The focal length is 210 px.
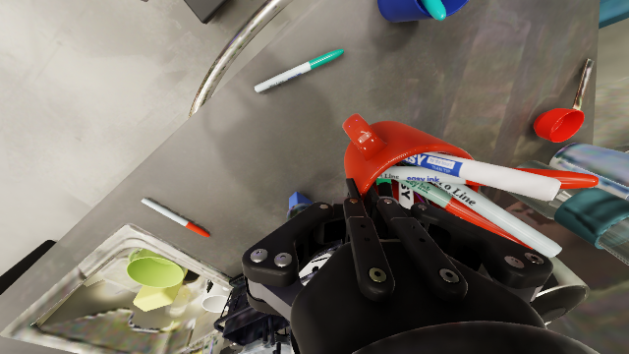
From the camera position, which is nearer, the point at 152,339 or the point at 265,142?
the point at 265,142

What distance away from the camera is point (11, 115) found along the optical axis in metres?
1.038

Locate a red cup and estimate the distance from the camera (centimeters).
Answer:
(362, 158), 16.3 centimeters

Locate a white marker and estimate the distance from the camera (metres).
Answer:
(474,200), 0.145 metres

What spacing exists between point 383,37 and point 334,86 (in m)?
0.096

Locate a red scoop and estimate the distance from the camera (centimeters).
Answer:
[552, 125], 37.3 centimeters

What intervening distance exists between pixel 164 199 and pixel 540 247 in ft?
1.667

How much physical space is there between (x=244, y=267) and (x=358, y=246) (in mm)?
47

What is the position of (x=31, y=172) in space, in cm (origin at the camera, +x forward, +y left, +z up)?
(119.2, 162.2, 2.5)

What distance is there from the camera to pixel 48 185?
1.241 m

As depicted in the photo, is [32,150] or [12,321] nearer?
[12,321]

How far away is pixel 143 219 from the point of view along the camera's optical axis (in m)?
0.421

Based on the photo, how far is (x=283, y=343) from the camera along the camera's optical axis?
0.469m

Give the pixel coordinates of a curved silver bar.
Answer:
(270, 8)

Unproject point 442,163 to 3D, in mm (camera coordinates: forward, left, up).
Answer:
(137, -85, 9)

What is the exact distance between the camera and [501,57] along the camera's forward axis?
342 millimetres

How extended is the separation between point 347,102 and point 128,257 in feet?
2.754

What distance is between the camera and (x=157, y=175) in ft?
1.233

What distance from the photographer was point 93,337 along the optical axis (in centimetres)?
64.4

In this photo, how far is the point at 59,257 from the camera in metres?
0.444

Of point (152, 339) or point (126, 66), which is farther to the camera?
point (126, 66)
